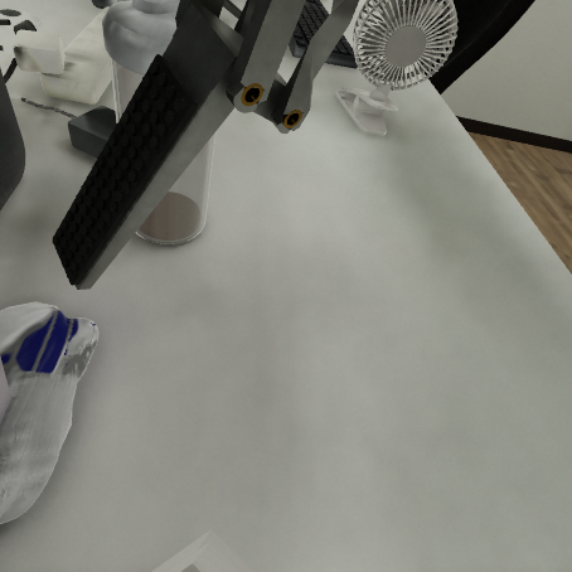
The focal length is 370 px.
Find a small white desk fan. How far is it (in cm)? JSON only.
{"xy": [387, 40], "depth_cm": 48.9}
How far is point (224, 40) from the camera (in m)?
0.085
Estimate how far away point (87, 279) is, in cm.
12.0
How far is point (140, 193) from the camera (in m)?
0.103
